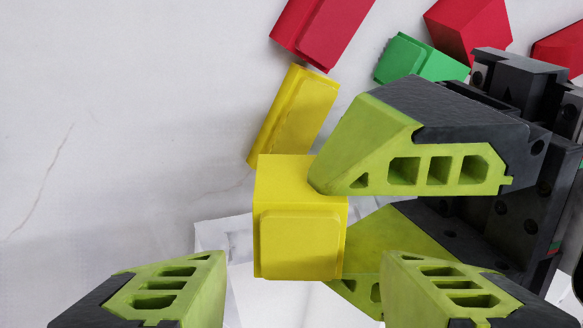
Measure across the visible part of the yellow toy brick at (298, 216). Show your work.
Real size: about 3.2 cm
Opposite edges: (252, 216), (346, 218)
Size in pixels = sqrt((346 - 252)^2 + (218 - 216)^2) = 94 px
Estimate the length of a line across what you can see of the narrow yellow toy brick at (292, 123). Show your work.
Real size: about 3.2 cm
Opposite edges: (268, 112), (316, 135)
Size in pixels = sqrt((316 - 268)^2 + (135 - 112)^2) = 53 px
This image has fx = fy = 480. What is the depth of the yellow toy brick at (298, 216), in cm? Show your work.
Depth = focal length * real size / size in pixels = 480 * 3.2 / 94 = 16.3 cm
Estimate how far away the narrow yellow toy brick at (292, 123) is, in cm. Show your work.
Depth = focal length * real size / size in pixels = 480 * 3.2 / 53 = 29.0 cm
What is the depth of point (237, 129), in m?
0.28
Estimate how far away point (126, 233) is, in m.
0.28
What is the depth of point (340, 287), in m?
0.18
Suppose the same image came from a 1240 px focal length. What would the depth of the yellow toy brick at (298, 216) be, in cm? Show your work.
Depth = focal length * real size / size in pixels = 1240 * 3.2 / 94 = 42.2 cm
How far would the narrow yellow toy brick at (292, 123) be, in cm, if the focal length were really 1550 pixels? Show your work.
Depth = focal length * real size / size in pixels = 1550 * 3.2 / 53 = 93.6 cm
